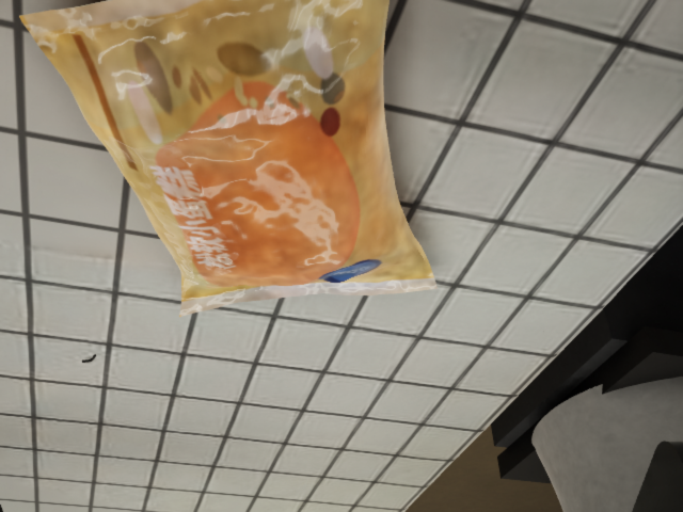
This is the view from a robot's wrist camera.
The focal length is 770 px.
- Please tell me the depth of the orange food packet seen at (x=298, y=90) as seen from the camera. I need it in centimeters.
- The camera is 22.8 cm from the orange food packet seen at (x=298, y=90).
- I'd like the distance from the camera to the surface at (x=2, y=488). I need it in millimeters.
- Depth: 543 mm.
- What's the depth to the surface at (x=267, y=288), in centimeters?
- It's 33.1 cm away.
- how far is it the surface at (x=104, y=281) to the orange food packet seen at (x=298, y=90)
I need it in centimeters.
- Around 17.0 cm, point to point.
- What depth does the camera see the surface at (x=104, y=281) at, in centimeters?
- Its depth is about 35.4 cm.
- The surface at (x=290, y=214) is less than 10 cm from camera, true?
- No.
